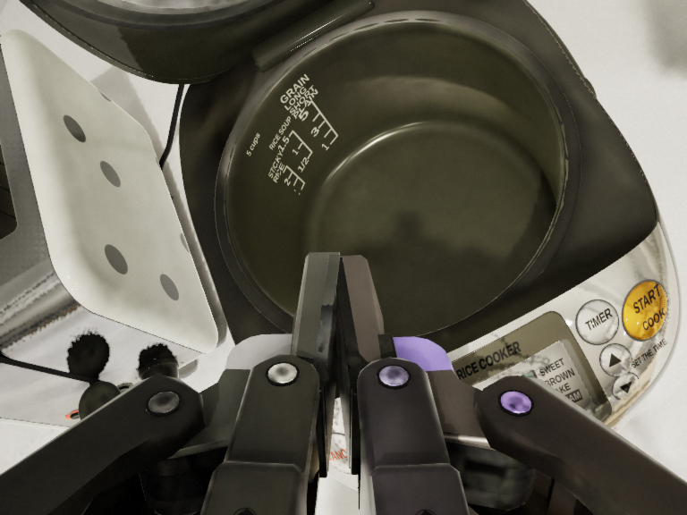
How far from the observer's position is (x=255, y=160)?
0.43 m

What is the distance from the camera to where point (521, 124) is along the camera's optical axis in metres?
0.43

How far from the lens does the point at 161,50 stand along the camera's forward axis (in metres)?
0.39

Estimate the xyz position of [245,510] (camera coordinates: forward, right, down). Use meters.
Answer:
(0.082, -0.012, 0.031)

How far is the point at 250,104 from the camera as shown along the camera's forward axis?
16.29 inches

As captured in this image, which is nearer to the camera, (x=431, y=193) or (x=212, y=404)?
(x=212, y=404)

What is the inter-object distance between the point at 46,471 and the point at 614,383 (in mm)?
260

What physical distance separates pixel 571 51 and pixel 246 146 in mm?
286

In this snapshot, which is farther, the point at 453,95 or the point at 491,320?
the point at 453,95

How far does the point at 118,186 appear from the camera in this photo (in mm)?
491

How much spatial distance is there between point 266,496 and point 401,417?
26 millimetres

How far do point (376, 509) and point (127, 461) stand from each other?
3.7 cm

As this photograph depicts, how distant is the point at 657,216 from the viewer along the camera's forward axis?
0.31 meters

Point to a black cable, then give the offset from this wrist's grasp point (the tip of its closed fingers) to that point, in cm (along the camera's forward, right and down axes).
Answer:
[176,106], offset (45.9, -15.2, -14.7)

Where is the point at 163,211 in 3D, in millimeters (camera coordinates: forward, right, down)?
(548, -149, -38)

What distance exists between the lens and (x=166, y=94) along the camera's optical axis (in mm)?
659

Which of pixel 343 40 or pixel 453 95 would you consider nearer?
pixel 343 40

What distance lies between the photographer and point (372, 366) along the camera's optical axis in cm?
11.1
